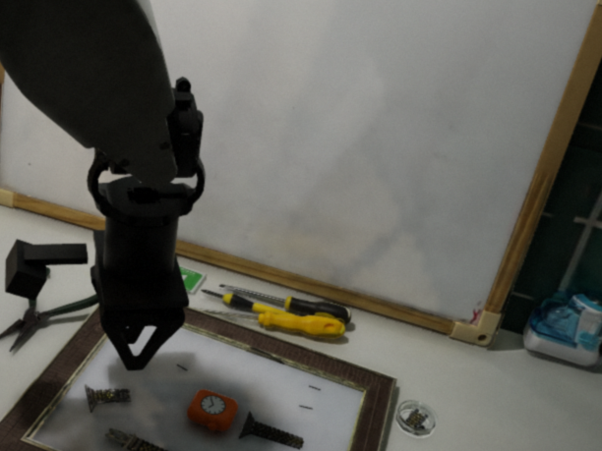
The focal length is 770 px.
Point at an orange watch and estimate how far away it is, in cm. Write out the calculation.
Location: (210, 403)
Edge pixels: (191, 401), (233, 419)
Size in pixels = √((233 - 191)² + (419 - 401)²) = 46 px
Real size ≈ 4.0 cm
Depth = focal length × real size / size in pixels = 770 × 4.0 / 46 = 67.0 cm
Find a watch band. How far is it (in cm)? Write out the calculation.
Location: (117, 394)
Edge pixels: (87, 398), (129, 389)
Size in pixels = √((129 - 87)² + (398 - 389)²) = 43 px
Real size ≈ 3.9 cm
Depth = focal length × real size / size in pixels = 770 × 3.9 / 43 = 69.8 cm
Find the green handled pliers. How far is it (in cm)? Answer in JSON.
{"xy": [30, 320], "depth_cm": 74.9}
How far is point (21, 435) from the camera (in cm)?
62.8
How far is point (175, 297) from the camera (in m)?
0.599
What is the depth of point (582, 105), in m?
0.725
